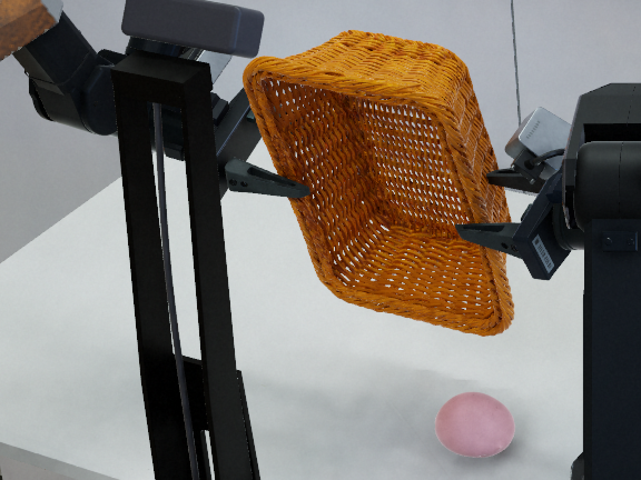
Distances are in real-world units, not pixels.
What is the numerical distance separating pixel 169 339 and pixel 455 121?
30.7cm

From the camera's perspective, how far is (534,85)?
253.4cm

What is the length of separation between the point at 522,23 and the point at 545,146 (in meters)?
0.538

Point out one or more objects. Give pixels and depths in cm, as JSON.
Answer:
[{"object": "pink peach", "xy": [461, 432], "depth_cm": 216.4}, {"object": "orange-brown wicker basket", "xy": [452, 98], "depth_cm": 204.3}]

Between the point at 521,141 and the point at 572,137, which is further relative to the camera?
the point at 521,141

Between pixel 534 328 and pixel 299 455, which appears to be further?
pixel 534 328

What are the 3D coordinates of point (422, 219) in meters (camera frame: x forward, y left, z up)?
(2.248, -0.090, 0.018)

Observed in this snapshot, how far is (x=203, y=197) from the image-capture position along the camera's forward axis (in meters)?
1.774

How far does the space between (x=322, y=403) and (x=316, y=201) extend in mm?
198

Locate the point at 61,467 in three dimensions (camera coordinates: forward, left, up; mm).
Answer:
(2258, 229, -202)

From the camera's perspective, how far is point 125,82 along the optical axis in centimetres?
175.7

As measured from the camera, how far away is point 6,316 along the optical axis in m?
2.487

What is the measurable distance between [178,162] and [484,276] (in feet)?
2.009

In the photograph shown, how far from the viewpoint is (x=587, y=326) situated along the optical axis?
1736 millimetres

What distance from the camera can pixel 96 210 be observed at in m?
2.662

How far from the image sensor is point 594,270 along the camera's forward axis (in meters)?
1.728

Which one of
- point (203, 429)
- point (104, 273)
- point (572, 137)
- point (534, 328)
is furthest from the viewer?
point (104, 273)

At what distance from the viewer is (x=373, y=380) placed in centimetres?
232.1
